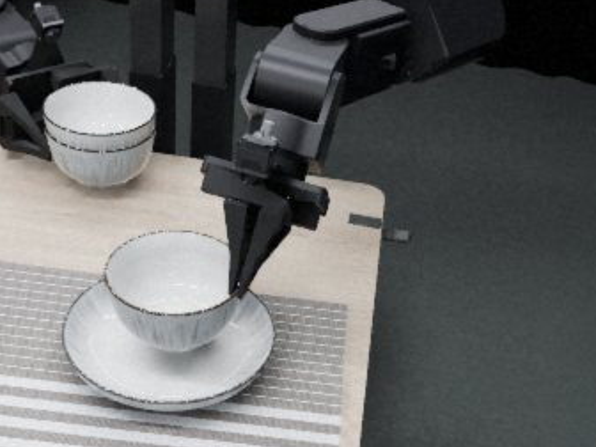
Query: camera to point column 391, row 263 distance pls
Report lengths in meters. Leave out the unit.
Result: 2.14
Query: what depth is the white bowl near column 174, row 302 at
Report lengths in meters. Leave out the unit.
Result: 0.86
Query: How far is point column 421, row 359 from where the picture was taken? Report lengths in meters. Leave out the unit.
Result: 1.89
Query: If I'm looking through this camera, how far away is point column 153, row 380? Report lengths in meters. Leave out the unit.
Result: 0.82
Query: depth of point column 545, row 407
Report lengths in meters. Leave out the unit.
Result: 1.81
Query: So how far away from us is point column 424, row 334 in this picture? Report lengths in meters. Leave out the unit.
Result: 1.95
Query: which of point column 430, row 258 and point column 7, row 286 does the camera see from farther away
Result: point column 430, row 258
